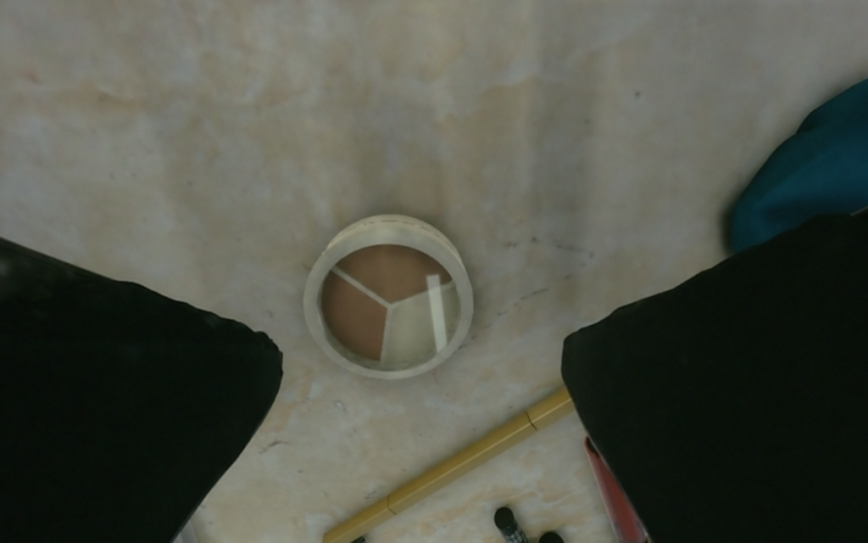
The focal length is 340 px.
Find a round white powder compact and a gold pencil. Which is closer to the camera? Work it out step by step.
Round white powder compact: at (446, 240), depth ~ 10.4 cm
Gold pencil: at (428, 487), depth ~ 14.5 cm
Compare the depths: 10.4 < 14.5
Answer: round white powder compact
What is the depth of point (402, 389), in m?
0.134
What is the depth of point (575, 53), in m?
0.095
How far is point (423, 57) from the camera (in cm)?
9.3
